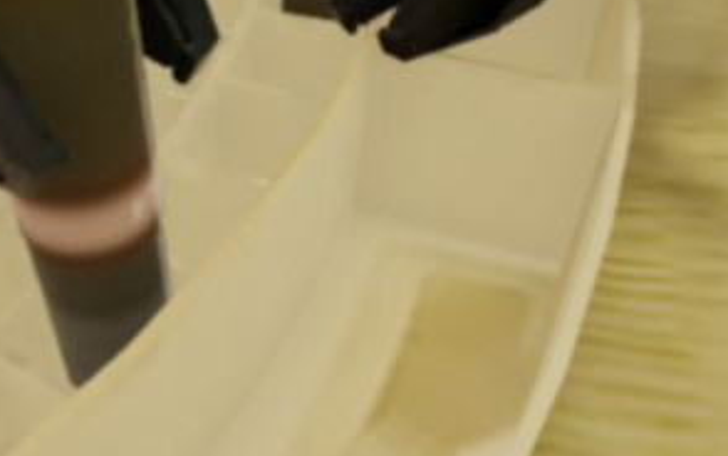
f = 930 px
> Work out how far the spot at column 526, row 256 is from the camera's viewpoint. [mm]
191
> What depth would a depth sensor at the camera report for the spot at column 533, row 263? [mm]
190
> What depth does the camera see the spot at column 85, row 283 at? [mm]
112
